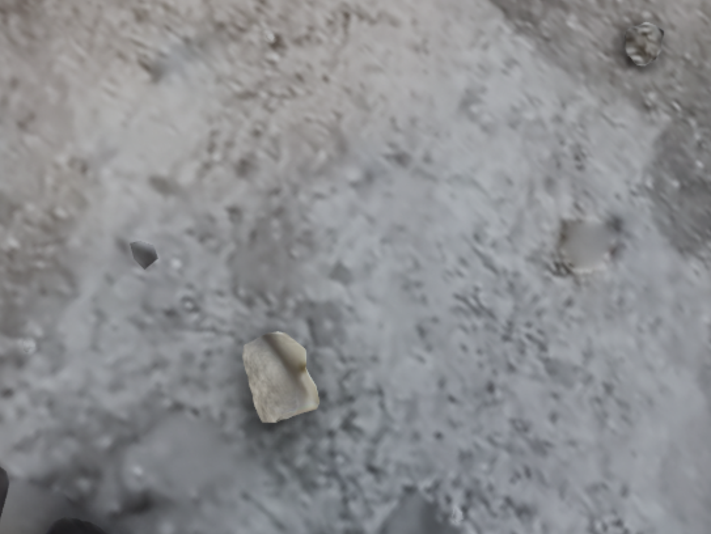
Operator: What's the distance to the small beige chunk located at <276, 385> from the camera position?
a. 11.4 cm
b. 19.3 cm
c. 32.5 cm
d. 6.8 cm
Robot: c
Operator: Which is the more distant of the point at <210, 458> and the point at <386, 93>?
a. the point at <210, 458>
b. the point at <386, 93>
Robot: b
Operator: How much distance separates the camera from the point at <266, 321>?
a. 36.9 cm
b. 58.4 cm
Robot: a
Operator: What distance is the point at <24, 135> from the camera at?
a. 69.6 cm
b. 11.4 cm
c. 20.9 cm
d. 38.1 cm
Robot: d
